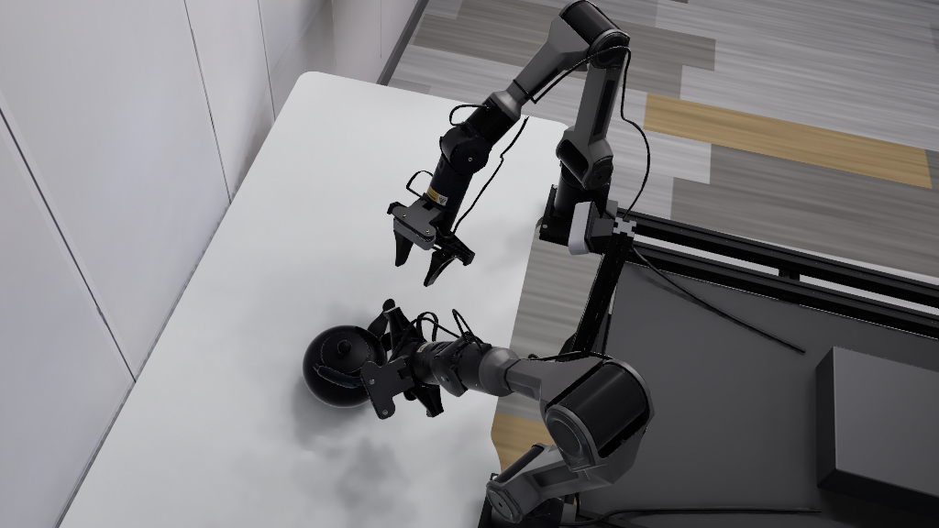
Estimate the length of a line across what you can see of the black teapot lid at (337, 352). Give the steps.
Physical span ~ 7.3 cm
Edge pixels: (320, 352), (368, 352)
Span in pixels = 368 - 320 = 48 px
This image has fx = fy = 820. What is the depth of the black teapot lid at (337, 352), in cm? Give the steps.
Distance from the camera = focal length * physical span / span in pixels = 820 * 7.3 / 48 = 124.7 cm
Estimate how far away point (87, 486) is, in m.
1.21
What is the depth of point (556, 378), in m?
0.84
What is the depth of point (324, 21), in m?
2.12
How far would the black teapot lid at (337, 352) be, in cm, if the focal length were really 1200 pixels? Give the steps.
Distance from the camera = focal length * physical span / span in pixels = 1200 * 7.3 / 48 = 182.5 cm
